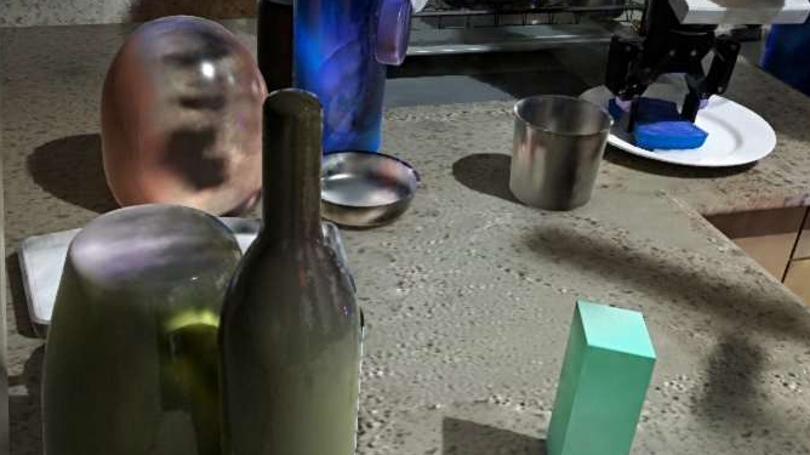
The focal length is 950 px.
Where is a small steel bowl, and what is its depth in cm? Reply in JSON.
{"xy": [387, 193], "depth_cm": 91.2}
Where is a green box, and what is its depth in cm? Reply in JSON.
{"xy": [591, 394], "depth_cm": 55.5}
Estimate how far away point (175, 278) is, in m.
0.454
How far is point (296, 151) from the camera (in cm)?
36.7
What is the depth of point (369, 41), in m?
0.891
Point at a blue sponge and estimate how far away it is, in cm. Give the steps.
Position in the image: (663, 132)
Edge pixels: (635, 120), (705, 131)
Span in pixels = sqrt((705 - 635)^2 + (131 - 120)^2) = 71 px
True span: about 7.7 cm
Distance = focal length * true span / span in pixels = 950 * 7.7 / 71 = 103.0 cm
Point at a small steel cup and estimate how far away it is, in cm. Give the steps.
Position in the image: (560, 181)
Edge pixels: (511, 150), (602, 156)
Span in pixels = sqrt((602 - 511)^2 + (156 - 150)^2) = 91 px
True span: about 8.4 cm
Distance = focal length * true span / span in pixels = 950 * 8.4 / 91 = 87.7 cm
